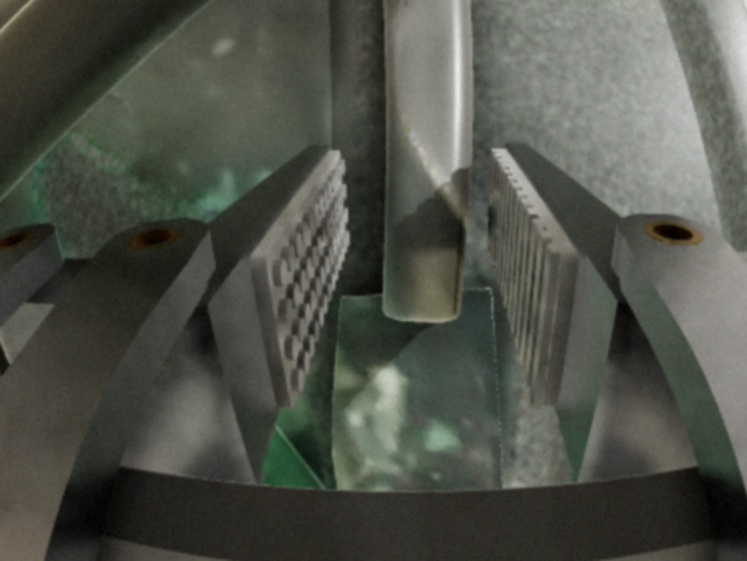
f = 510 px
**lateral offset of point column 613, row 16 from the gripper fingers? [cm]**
right 5.4

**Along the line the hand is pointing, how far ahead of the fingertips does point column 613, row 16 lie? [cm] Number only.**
4.0

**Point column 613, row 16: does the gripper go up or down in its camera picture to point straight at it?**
up

